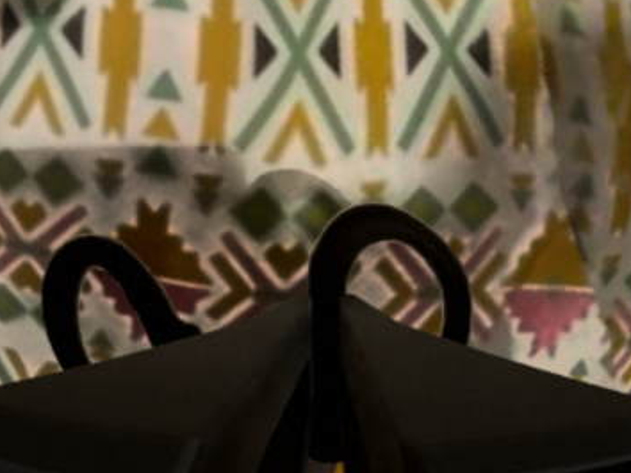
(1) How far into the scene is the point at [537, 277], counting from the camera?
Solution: Around 0.133 m
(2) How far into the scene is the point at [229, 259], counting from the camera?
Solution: Around 0.130 m
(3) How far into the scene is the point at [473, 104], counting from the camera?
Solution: Around 0.121 m
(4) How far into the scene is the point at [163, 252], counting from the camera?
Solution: Around 0.129 m
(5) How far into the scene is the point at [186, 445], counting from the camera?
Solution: Around 0.029 m
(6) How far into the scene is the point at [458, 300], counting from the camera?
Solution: Around 0.096 m
